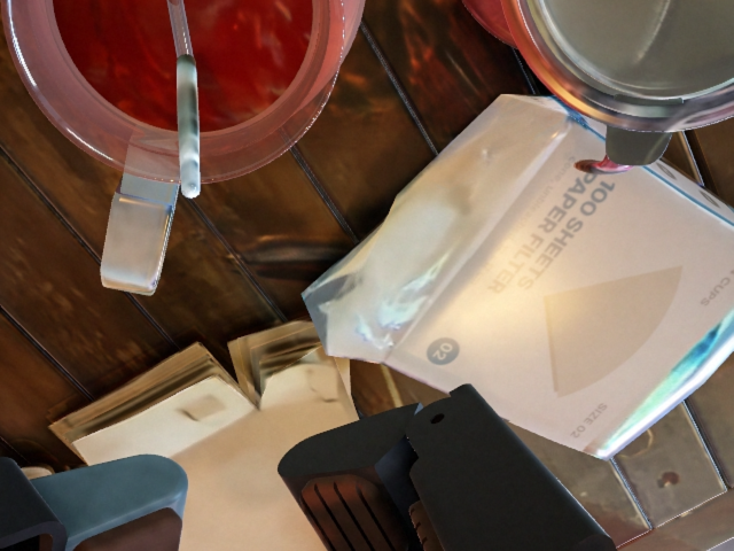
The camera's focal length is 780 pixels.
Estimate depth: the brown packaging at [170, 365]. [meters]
0.374 meters
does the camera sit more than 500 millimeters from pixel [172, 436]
Nope
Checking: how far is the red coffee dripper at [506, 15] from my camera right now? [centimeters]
22.4 centimeters
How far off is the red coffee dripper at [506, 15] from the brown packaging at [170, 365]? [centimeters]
23.3 centimeters
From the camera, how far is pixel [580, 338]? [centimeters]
35.9 centimeters
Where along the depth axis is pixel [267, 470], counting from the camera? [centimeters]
40.6 centimeters
